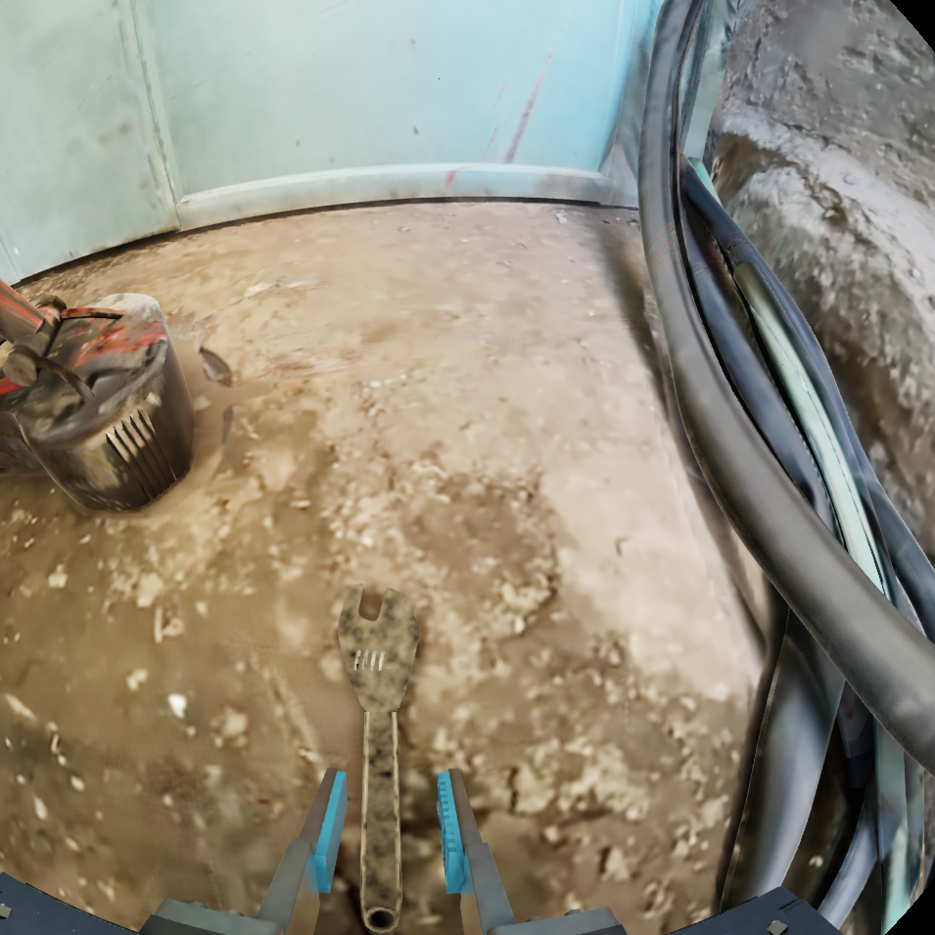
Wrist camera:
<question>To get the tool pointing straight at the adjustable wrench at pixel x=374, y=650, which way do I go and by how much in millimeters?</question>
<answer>left: 9 mm, up: 40 mm</answer>
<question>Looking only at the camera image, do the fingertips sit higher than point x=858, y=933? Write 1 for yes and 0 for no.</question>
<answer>1</answer>
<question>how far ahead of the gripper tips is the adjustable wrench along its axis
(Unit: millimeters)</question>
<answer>about 50 mm</answer>
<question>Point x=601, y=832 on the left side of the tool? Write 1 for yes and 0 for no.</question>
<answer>0</answer>
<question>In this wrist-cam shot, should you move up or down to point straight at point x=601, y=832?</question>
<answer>down</answer>
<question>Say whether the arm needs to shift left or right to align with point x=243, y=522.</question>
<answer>left</answer>
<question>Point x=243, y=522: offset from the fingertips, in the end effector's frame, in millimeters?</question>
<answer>left: 82 mm, up: 94 mm, forward: 91 mm</answer>
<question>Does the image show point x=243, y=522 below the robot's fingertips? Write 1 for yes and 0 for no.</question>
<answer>0</answer>
